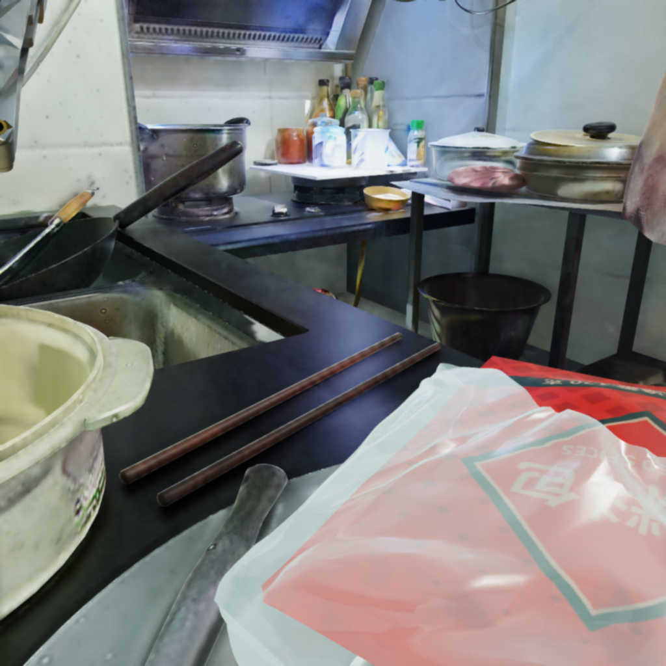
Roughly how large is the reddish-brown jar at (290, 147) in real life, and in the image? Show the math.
True size ≈ 10.7 cm
Endpoints: (290, 127), (290, 164)
Size in the image = 164 − 127 = 37 px
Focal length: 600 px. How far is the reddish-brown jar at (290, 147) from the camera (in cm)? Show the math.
Distance from the camera = focal length × true size / size in the image = 600 × 10.7 / 37 = 173.5 cm
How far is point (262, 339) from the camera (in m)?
0.582
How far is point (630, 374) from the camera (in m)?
1.231
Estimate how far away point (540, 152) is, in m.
1.163
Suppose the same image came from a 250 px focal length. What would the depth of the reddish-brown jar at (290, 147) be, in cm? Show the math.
Distance from the camera = focal length × true size / size in the image = 250 × 10.7 / 37 = 72.3 cm
